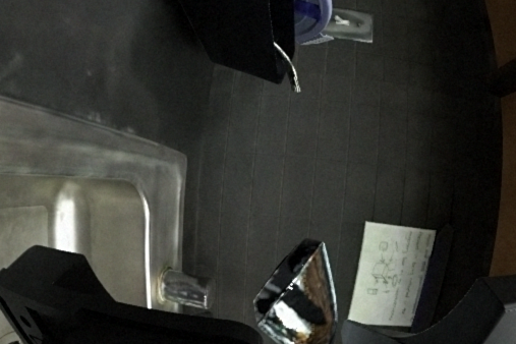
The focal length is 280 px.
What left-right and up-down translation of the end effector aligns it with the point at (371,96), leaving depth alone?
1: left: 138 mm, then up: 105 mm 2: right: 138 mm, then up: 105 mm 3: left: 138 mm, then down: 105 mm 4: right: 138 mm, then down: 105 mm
2
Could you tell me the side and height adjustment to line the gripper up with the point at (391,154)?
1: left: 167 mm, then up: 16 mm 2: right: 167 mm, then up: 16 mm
2
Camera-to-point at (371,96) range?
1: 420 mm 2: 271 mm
1
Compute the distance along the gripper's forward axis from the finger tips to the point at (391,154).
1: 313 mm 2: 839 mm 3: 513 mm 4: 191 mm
1
